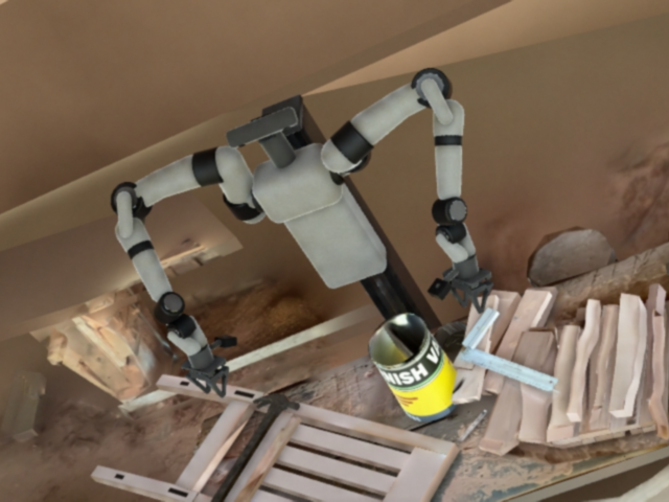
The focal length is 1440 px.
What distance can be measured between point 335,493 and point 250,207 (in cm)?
72.4

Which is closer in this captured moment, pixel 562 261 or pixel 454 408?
pixel 454 408

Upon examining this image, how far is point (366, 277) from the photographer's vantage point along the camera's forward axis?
3.85 m

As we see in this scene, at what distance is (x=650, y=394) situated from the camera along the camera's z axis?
10.154ft

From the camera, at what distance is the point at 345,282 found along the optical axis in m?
3.69

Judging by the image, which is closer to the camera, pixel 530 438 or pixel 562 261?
pixel 530 438

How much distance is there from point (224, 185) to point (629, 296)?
992mm

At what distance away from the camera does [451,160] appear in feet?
10.71

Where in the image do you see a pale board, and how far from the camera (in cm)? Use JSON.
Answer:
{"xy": [471, 389], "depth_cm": 333.4}

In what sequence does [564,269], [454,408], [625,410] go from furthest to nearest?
[564,269]
[454,408]
[625,410]

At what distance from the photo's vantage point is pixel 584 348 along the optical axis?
324.3 cm

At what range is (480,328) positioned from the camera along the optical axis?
343.1 centimetres

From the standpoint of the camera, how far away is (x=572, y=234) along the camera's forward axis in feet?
12.70

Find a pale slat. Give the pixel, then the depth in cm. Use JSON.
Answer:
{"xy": [583, 345], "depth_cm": 325.1}

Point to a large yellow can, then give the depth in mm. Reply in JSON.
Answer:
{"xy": [409, 352], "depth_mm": 3498}

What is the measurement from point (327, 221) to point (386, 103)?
390 millimetres

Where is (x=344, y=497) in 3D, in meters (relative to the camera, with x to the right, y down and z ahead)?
(0.023, 0.571, 3.336)

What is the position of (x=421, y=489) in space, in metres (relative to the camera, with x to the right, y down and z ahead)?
(0.197, 0.539, 3.247)

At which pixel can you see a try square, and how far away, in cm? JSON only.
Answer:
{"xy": [469, 342], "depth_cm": 341.8}

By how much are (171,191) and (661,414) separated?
126.6 centimetres

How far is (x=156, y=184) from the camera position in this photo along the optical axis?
3.47m
